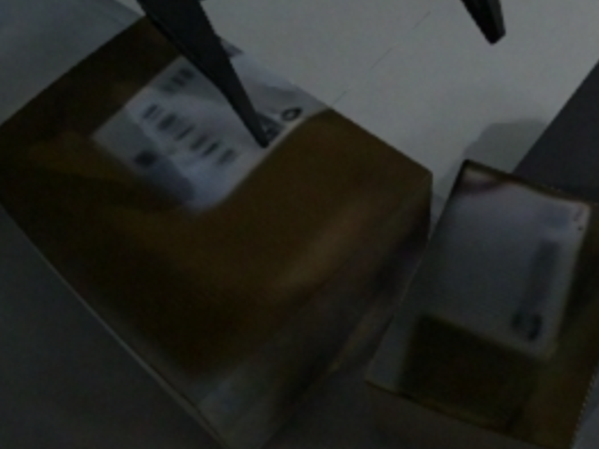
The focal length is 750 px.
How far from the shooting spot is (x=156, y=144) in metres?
0.34

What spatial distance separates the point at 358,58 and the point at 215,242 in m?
1.44

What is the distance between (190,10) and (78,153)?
0.367ft

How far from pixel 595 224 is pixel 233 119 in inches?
6.59

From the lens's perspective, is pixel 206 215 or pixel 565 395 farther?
pixel 206 215

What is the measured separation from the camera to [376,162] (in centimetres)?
31.4

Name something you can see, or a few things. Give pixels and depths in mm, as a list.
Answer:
- small brown box (479, 347): 282 mm

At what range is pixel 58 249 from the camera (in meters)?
0.31

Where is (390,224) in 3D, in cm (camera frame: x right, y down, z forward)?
(3.7, 0.0, 30.3)

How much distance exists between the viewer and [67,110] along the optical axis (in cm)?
35.3

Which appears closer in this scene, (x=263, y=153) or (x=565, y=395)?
(x=565, y=395)

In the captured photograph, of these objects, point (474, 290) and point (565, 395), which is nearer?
point (565, 395)

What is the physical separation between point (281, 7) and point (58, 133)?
5.064ft

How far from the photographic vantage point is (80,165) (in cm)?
33.4

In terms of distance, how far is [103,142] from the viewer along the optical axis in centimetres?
33.9

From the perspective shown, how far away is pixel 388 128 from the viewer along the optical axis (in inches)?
61.47

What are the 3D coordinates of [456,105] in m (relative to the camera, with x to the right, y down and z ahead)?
(0.338, -0.254, 1.571)

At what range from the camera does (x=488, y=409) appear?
0.27 meters
